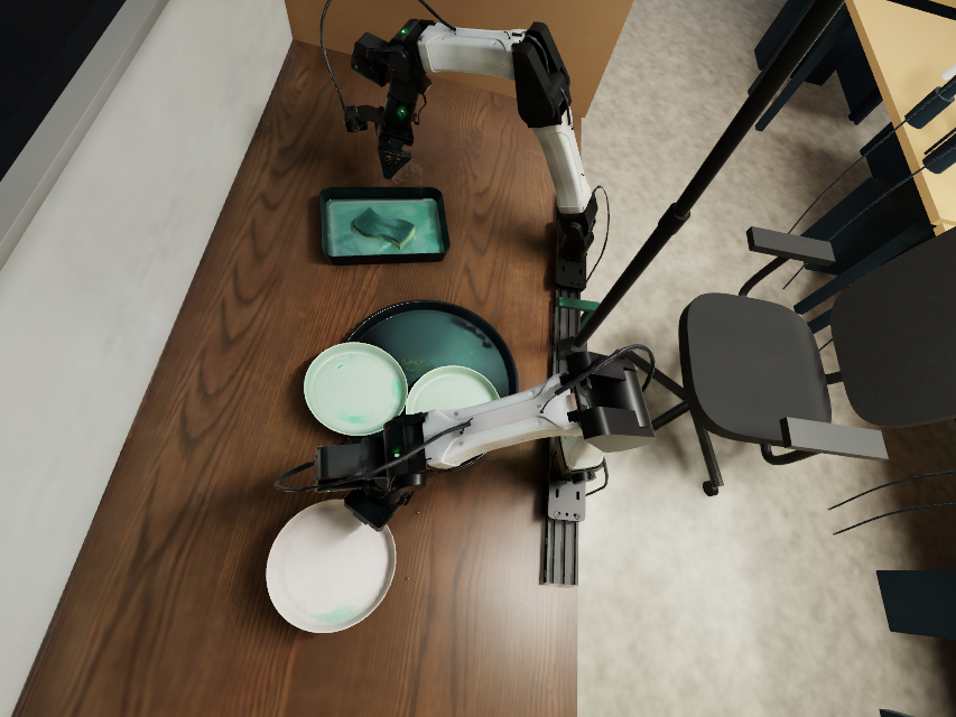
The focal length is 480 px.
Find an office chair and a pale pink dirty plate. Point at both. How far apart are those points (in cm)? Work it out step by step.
Office chair: pixel (732, 347), depth: about 146.1 cm
Pale pink dirty plate: pixel (349, 556), depth: about 74.1 cm
Difference in the image plane: about 100.6 cm
Depth difference = 146.1 - 74.1 = 72.0 cm
Distance = sqrt(difference in the image plane^2 + depth difference^2) = sqrt(100.6^2 + 72.0^2) = 123.7 cm
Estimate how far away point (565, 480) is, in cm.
87.6
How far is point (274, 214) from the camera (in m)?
1.04
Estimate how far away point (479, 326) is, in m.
1.02
